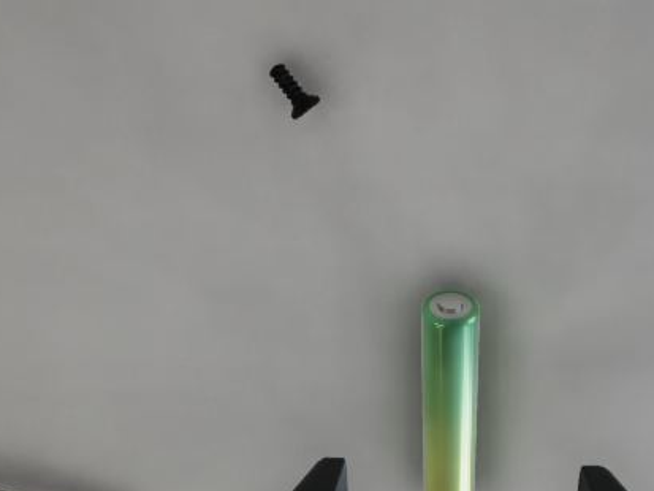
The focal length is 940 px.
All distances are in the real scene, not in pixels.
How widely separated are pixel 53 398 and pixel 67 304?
1.9 cm

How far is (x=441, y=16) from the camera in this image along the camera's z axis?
106 mm

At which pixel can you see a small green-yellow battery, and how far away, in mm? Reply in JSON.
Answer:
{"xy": [441, 483], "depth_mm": 137}

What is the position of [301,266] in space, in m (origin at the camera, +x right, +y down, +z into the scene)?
(-0.003, 0.003, 0.128)

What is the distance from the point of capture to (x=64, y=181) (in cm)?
12.5

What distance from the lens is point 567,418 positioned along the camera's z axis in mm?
138

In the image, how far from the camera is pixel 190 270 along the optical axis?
130 mm

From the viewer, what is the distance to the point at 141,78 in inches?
4.53

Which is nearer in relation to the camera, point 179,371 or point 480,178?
point 480,178

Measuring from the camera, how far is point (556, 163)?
4.50 inches

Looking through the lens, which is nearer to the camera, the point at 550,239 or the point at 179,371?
the point at 550,239

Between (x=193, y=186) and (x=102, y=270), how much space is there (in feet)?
0.066

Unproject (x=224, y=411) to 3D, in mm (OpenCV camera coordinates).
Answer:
(-15, 25, 145)

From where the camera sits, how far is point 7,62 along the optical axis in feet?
0.381

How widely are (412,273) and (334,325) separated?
0.014 meters

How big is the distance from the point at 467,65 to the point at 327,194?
0.025m

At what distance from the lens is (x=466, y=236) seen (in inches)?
4.80
